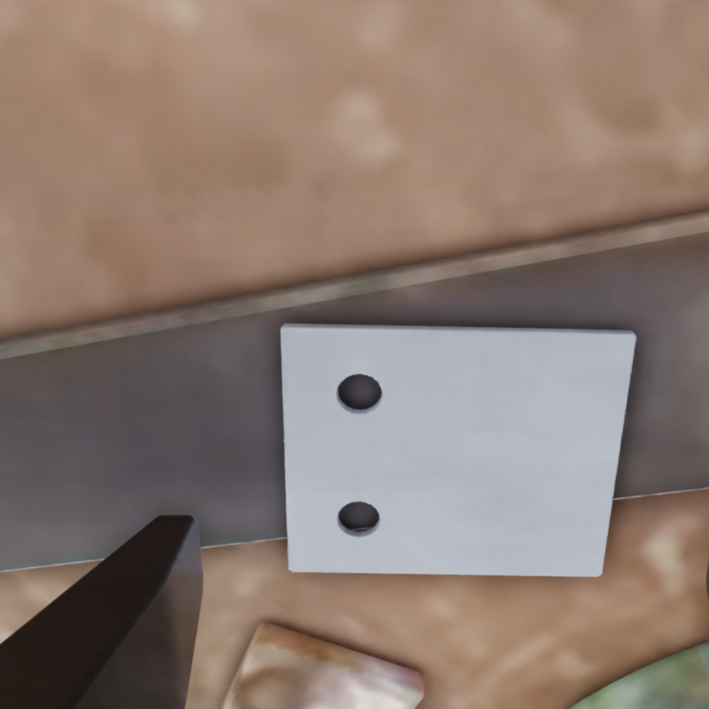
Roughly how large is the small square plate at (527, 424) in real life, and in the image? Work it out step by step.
True size: about 4.3 cm
Opposite edges: (284, 447), (619, 453)
Apparent size = sqrt((619 - 284)^2 + (453 - 447)^2) = 335 px
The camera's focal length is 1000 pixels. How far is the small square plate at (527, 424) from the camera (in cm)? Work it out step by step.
Depth = focal length * true size / apparent size = 1000 * 4.3 / 335 = 12.8 cm
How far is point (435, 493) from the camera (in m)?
0.13
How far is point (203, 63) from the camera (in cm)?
11.2
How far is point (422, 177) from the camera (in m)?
0.12
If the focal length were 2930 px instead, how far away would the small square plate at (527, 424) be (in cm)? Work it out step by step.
Depth = focal length * true size / apparent size = 2930 * 4.3 / 335 = 37.6 cm
